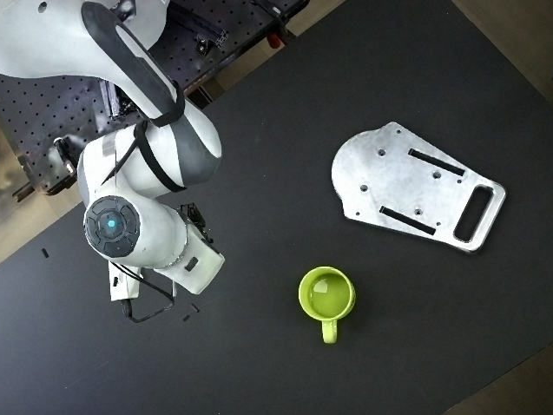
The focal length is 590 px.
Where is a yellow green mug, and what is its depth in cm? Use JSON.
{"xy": [325, 291], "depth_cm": 102.9}
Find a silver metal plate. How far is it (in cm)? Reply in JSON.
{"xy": [408, 188], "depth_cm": 101.3}
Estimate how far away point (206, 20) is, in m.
1.147
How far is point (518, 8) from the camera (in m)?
1.785
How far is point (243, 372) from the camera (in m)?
1.051
